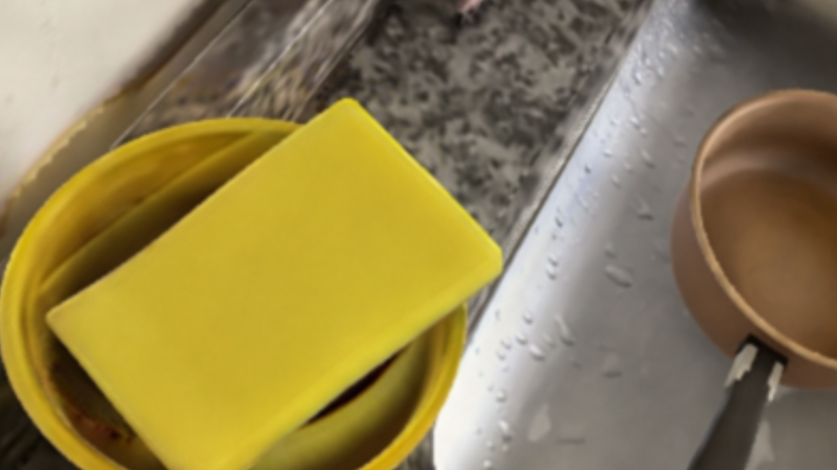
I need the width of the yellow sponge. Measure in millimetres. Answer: 66 millimetres
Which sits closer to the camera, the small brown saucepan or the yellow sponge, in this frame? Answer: the yellow sponge
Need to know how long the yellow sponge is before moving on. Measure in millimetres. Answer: 104 millimetres
